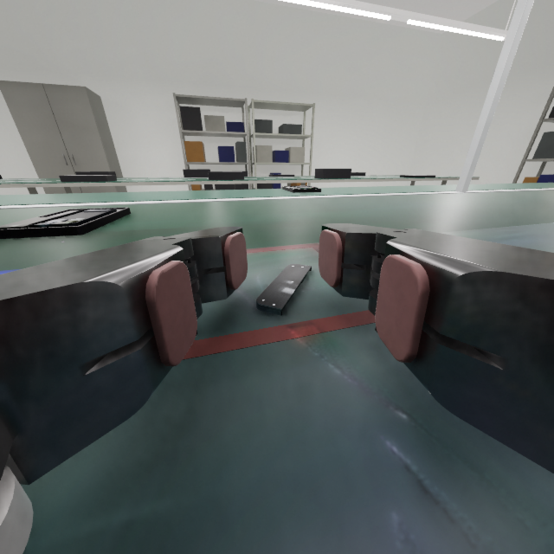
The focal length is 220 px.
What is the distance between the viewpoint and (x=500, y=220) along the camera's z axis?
0.422 meters

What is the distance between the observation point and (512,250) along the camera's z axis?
0.055 meters

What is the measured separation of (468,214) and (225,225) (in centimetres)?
52.0

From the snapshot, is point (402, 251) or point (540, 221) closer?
point (402, 251)

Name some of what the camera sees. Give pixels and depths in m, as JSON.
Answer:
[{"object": "open phone", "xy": [77, 221], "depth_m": 0.349}]

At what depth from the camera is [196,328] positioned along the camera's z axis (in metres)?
0.080

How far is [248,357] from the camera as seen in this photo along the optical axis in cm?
10.8

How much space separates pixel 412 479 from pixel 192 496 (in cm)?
6.4

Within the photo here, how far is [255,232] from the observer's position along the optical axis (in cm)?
34.4

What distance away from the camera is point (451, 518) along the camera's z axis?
5.8 centimetres

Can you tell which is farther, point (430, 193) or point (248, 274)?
point (430, 193)

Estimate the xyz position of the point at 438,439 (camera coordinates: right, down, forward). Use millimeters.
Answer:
(55, 55, 75)

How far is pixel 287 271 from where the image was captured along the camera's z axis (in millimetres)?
186

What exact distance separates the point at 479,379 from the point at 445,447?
0.149 feet

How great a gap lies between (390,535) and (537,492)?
0.046 meters

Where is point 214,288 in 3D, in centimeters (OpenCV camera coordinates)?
(-3.2, 0.6, 11.2)

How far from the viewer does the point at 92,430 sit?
48 mm
